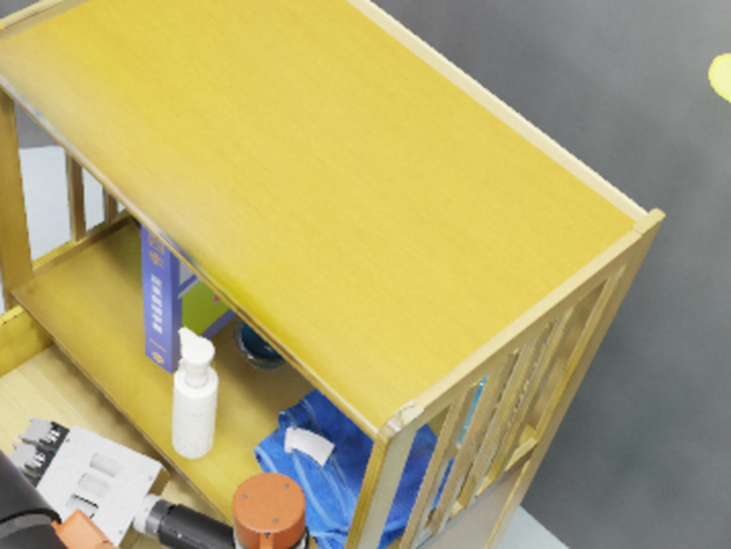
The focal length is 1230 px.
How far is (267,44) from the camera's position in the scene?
1.27 metres

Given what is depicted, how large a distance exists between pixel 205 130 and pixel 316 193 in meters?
0.13

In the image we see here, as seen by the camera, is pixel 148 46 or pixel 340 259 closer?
pixel 340 259

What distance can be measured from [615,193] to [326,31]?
1.138 feet

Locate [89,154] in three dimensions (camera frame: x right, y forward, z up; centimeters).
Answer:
(-25.6, 113.9, 11.1)

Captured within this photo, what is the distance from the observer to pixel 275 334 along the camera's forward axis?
104.2cm

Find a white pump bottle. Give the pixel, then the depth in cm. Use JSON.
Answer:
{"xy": [185, 439], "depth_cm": 135.2}

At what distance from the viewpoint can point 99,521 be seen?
4.129ft

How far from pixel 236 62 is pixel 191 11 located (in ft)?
0.28

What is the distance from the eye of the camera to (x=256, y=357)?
1.47 m

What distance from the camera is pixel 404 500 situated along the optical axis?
4.292 ft

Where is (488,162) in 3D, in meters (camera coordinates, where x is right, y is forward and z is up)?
(0.119, 1.203, 0.108)

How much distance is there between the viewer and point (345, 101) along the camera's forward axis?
123.0 cm

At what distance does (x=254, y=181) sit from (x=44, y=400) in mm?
556

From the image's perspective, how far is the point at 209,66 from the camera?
123.4 cm

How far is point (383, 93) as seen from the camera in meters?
1.25

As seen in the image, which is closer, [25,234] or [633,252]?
[633,252]

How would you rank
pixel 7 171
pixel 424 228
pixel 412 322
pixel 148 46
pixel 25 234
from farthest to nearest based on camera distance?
pixel 25 234
pixel 7 171
pixel 148 46
pixel 424 228
pixel 412 322
